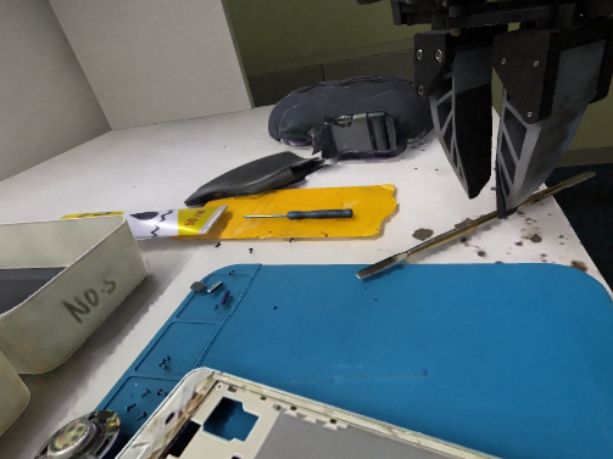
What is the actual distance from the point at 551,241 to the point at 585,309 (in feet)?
0.17

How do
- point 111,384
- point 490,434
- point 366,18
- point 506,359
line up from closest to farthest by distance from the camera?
point 490,434
point 506,359
point 111,384
point 366,18

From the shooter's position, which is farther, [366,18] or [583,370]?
[366,18]

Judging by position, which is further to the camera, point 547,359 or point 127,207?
point 127,207

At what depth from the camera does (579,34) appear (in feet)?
0.41

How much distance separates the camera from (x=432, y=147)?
32.7 cm

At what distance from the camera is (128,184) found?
415 millimetres

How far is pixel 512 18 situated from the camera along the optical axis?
0.13m

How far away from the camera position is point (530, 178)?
16.2 centimetres

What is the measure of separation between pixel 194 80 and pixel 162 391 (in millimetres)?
589

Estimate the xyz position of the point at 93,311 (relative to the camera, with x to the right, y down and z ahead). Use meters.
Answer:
(-0.109, 0.043, 0.200)

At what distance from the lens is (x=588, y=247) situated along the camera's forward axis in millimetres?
1328

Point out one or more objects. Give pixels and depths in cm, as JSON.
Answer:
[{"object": "round speaker", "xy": [72, 446], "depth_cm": 12.9}, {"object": "small screwdriver", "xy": [304, 216], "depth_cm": 25.1}, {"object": "white tray", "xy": [95, 251], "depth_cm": 20.1}, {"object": "black bag", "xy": [350, 130], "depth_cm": 31.8}]

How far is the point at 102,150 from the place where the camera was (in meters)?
0.59

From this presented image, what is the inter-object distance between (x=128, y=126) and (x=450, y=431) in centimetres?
75.1

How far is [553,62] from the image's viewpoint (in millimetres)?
125

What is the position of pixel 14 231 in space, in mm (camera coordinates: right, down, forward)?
(-193, 2, 261)

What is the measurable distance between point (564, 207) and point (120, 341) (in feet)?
6.16
